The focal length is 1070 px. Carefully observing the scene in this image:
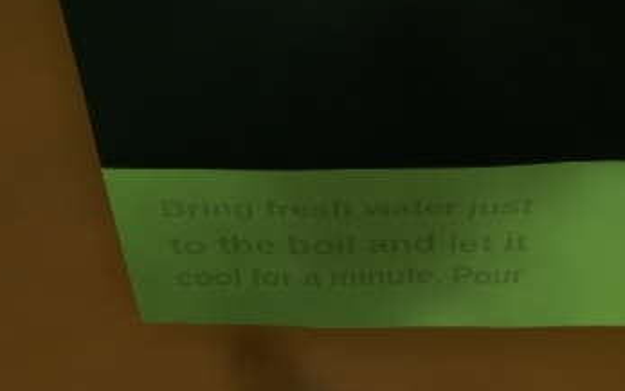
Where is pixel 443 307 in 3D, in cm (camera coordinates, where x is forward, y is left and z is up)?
(14.0, -1.7, -1.5)

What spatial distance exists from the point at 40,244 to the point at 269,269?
3.1 cm

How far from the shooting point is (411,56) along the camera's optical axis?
11.4 cm

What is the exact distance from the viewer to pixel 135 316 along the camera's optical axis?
152 millimetres

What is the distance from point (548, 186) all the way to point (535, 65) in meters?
0.017

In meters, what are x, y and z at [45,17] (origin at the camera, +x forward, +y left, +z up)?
(0.119, 0.029, 0.019)

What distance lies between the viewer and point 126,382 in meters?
0.162

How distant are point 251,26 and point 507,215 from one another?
0.039 metres

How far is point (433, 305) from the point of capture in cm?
14.0

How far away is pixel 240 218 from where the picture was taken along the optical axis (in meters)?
0.132

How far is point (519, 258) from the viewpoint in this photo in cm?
13.3

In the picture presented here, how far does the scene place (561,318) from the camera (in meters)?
0.140

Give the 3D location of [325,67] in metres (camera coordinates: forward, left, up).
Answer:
(0.116, -0.001, 0.014)

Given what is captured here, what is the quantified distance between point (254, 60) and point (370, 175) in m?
0.020

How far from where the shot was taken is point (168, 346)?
0.156m

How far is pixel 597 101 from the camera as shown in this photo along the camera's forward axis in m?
0.117

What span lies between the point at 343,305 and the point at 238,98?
0.035 meters

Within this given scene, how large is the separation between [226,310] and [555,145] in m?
0.050
